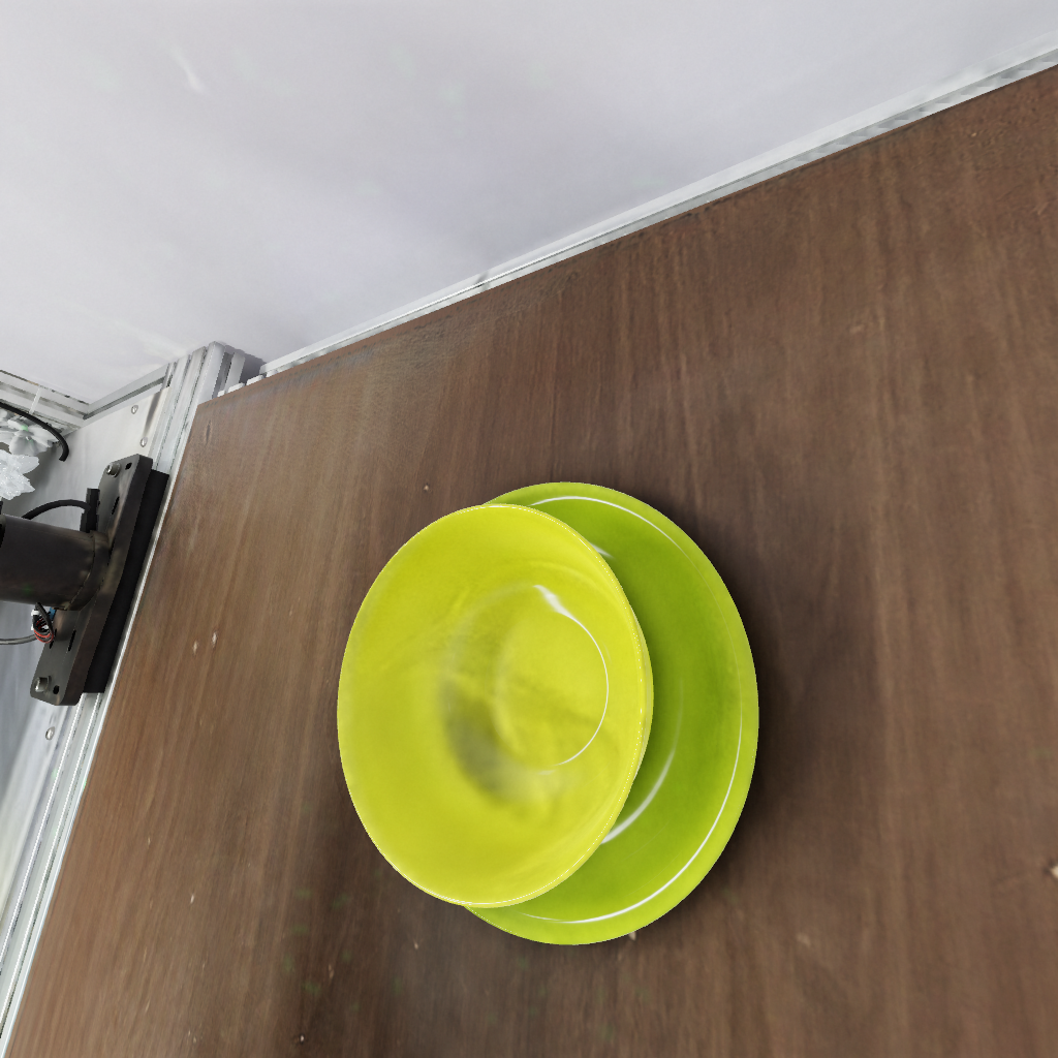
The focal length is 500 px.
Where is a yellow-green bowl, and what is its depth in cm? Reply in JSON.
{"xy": [458, 781], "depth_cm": 17.9}
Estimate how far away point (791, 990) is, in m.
0.133
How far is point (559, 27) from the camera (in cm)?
22.1
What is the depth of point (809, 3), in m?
0.207
